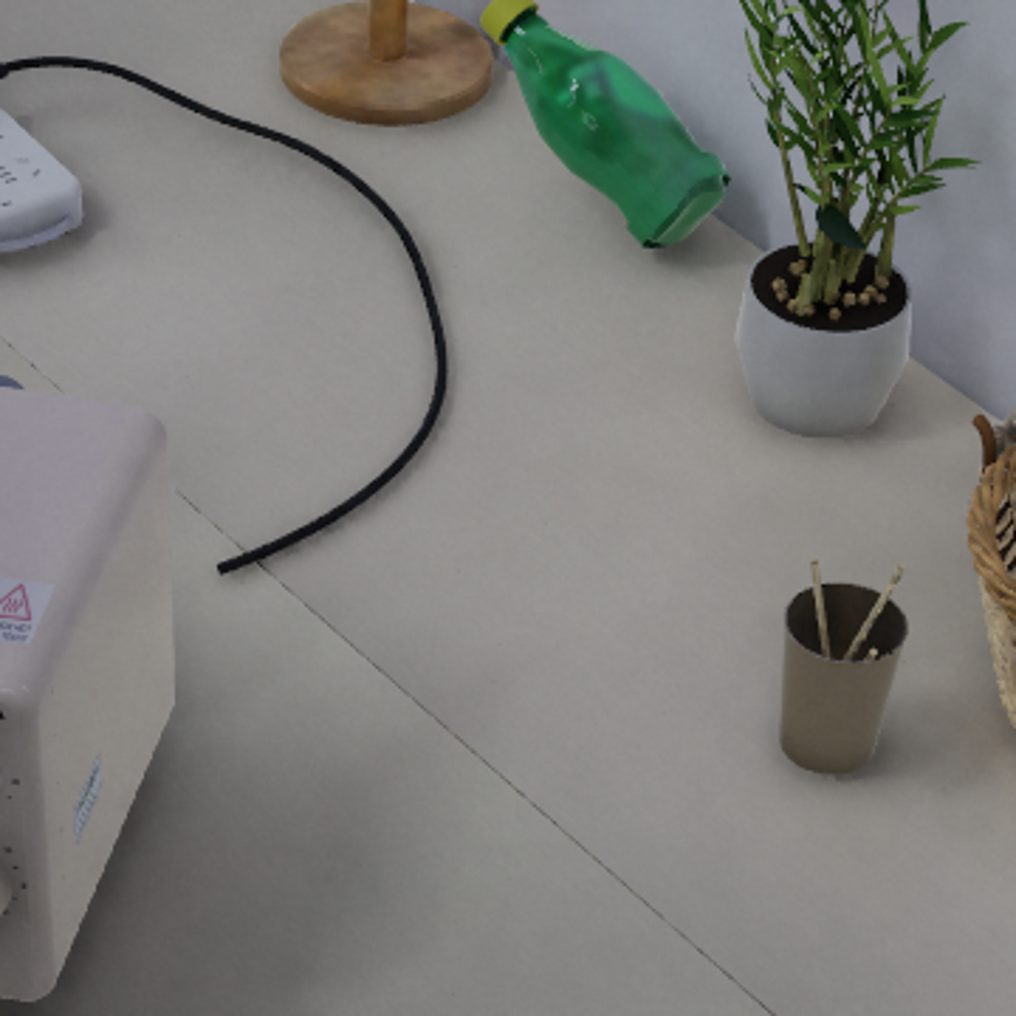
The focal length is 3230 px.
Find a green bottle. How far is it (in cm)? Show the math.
Location: (650, 193)
Opposite edges: (563, 163), (647, 81)
Apparent size = sqrt((647 - 563)^2 + (163 - 81)^2) = 117 px
Real size: about 6.2 cm
Depth = focal length * real size / apparent size = 3230 * 6.2 / 117 = 171.2 cm
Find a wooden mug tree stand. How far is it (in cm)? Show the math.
Location: (351, 71)
Opposite edges: (279, 63), (493, 63)
Apparent size = 493 - 279 = 214 px
Real size: about 12.0 cm
Depth = focal length * real size / apparent size = 3230 * 12.0 / 214 = 181.1 cm
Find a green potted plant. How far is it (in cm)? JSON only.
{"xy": [808, 340], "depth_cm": 155.4}
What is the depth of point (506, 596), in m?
1.480
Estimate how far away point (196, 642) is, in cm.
143.5
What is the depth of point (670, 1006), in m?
1.291
